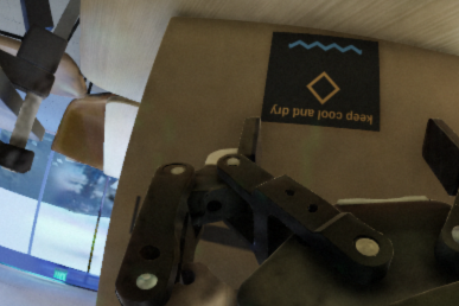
fingers -> the point at (x=391, y=45): lateral, vertical, depth in inches?
1.6 inches to the right / 1.2 inches up / 2.2 inches forward
